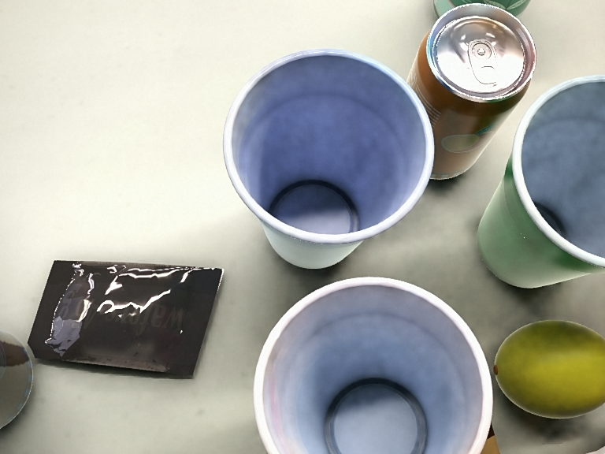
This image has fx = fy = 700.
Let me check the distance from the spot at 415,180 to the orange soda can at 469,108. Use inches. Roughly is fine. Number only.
2
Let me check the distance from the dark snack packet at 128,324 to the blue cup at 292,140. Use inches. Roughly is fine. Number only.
5
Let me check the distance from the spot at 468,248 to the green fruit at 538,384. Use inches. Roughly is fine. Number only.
4
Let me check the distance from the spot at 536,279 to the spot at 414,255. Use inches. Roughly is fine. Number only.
3
